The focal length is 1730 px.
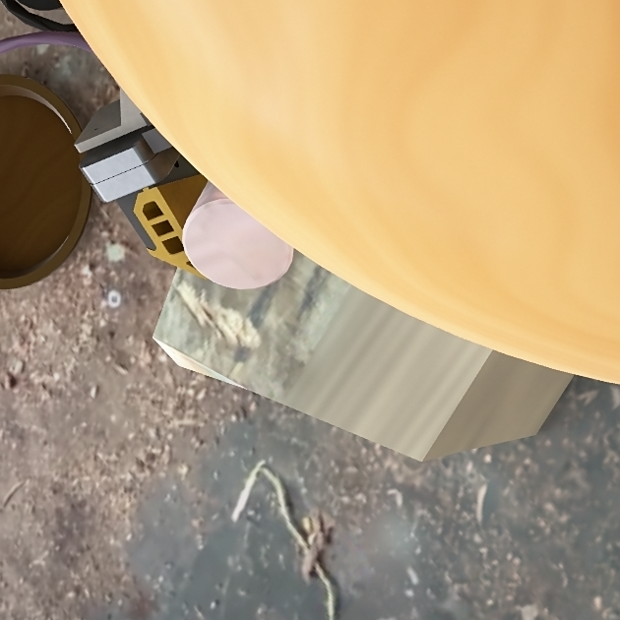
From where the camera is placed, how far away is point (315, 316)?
0.995 meters

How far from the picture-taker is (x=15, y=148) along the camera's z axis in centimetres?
131.3

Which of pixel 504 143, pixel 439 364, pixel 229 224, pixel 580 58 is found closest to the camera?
pixel 580 58

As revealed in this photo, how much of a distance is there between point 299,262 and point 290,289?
0.017m

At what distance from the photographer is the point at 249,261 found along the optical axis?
916mm

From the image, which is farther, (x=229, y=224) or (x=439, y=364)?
(x=439, y=364)

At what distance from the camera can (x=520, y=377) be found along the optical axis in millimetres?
1026

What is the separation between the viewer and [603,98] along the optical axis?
409 millimetres

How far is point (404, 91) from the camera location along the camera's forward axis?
0.434 metres

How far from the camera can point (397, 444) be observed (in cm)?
97.5

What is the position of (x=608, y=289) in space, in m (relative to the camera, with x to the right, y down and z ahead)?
(0.078, -0.005, 0.452)

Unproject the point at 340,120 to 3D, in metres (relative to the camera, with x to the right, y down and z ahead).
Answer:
(0.008, -0.050, 0.454)

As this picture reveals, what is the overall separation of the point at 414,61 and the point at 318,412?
58.4cm

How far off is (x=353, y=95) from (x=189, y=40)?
5.6 cm

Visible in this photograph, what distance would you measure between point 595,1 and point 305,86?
0.091m

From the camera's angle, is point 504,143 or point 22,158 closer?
point 504,143

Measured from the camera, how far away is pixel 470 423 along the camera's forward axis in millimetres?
1002

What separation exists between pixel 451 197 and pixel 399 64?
0.041m

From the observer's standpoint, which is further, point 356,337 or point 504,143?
point 356,337

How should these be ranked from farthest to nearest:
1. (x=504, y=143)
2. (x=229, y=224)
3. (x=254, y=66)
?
(x=229, y=224), (x=254, y=66), (x=504, y=143)

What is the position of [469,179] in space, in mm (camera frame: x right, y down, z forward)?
(41, -34, 444)

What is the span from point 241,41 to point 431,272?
0.082 m

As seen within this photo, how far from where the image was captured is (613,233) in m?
0.437
